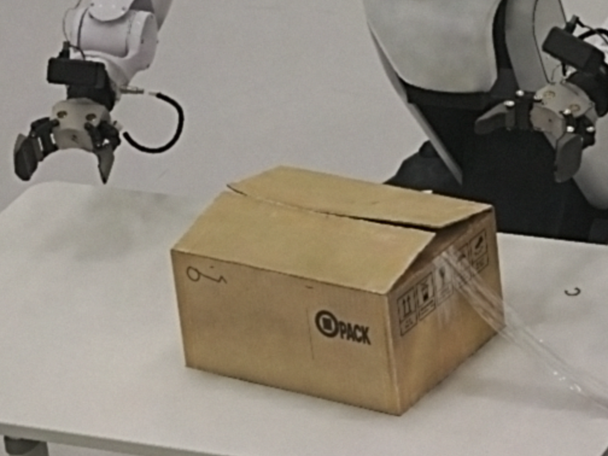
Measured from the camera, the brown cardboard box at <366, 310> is 436 centimeters away.
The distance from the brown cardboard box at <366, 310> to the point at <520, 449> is 24 centimeters.
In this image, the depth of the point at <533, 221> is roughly 538 centimeters.
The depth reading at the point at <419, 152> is 561 centimeters.
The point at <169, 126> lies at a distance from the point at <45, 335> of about 203 centimeters.
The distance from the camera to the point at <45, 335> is 467 centimeters.
